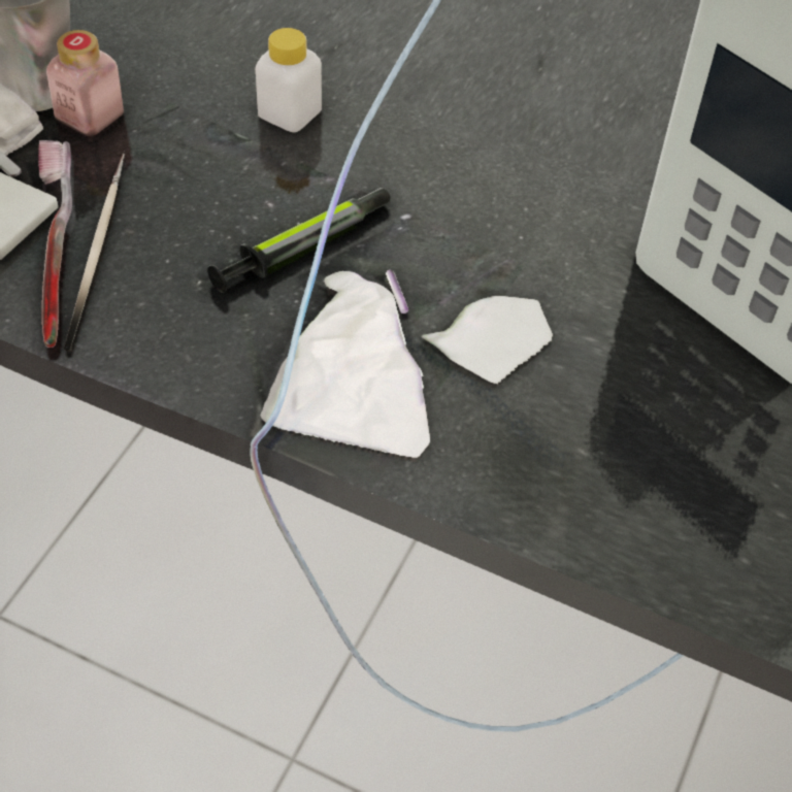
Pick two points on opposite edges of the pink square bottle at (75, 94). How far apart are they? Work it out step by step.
Real size ≈ 4.9 cm
Edges: (51, 98), (120, 89)
Size in the image = √((120 - 51)² + (98 - 89)²) = 70 px
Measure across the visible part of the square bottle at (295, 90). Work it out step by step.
Real size ≈ 4.7 cm
Edges: (256, 92), (321, 89)
Size in the image = √((321 - 256)² + (92 - 89)²) = 65 px
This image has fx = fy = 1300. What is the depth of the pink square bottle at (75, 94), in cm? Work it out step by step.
Distance from the camera = focal length · real size / size in the image = 1300 · 4.9 / 70 = 91.0 cm
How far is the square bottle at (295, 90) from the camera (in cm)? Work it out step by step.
Distance from the camera = focal length · real size / size in the image = 1300 · 4.7 / 65 = 94.0 cm
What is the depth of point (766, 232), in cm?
76.7
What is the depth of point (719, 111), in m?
0.745
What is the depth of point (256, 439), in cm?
76.7
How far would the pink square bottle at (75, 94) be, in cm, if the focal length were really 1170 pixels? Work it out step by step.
Distance from the camera = focal length · real size / size in the image = 1170 · 4.9 / 70 = 81.9 cm
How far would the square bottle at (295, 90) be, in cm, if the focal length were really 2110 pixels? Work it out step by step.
Distance from the camera = focal length · real size / size in the image = 2110 · 4.7 / 65 = 152.6 cm
